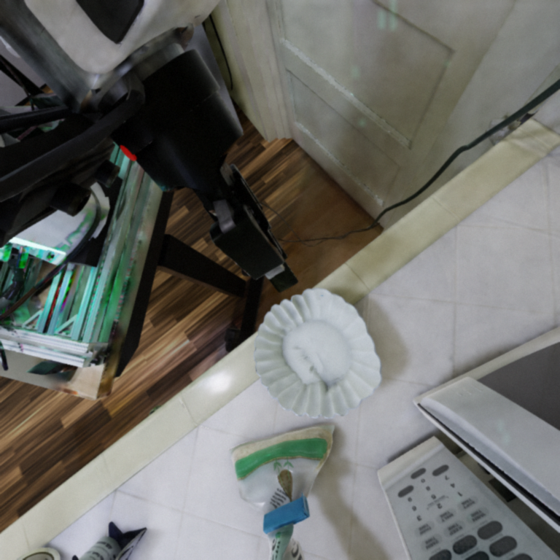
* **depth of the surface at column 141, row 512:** 35 cm
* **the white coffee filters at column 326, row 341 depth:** 31 cm
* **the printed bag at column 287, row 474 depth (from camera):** 27 cm
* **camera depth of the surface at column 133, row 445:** 36 cm
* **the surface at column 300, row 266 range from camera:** 131 cm
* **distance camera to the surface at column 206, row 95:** 14 cm
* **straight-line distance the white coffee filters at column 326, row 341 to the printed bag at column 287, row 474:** 15 cm
